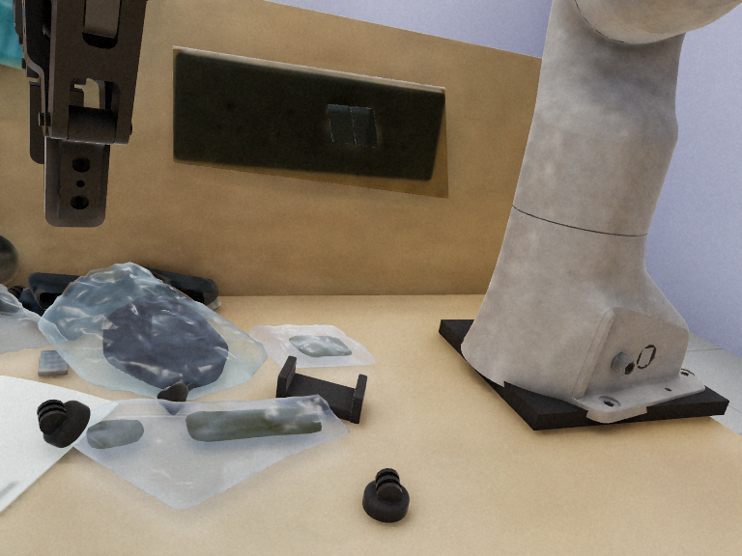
Prompt: Let's figure out how wide the dark rectangular panel at (354, 113) is.
Response: Around 0.108 meters, I'd say.

Prompt: Longest side of the dark rectangular panel at (354, 113) — how long?
Response: 0.282 meters end to end.

Prompt: What distance is the dark rectangular panel at (354, 113) from the camera at?
Response: It's roughly 0.554 meters from the lens.

